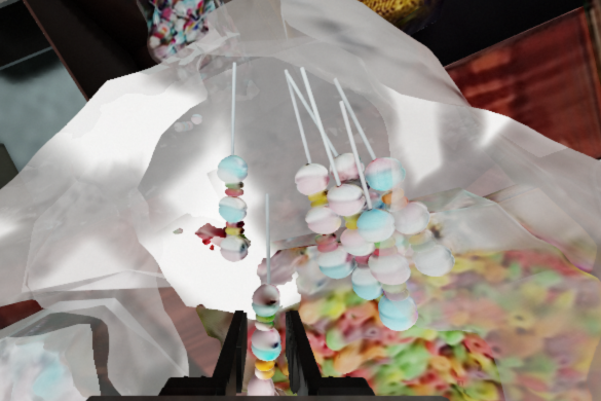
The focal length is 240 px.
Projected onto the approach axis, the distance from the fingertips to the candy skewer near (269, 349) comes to 2.2 centimeters.
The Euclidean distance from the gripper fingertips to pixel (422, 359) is 16.9 centimeters.
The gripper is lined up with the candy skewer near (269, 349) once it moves 0.3 centimeters to the right and 2.8 centimeters down.
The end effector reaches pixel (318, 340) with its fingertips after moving 4.7 centimeters to the right, 2.6 centimeters down and 3.1 centimeters forward.
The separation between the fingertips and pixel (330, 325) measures 6.7 centimeters.
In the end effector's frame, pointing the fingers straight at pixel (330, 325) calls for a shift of 5.7 centimeters to the right and 1.3 centimeters down.
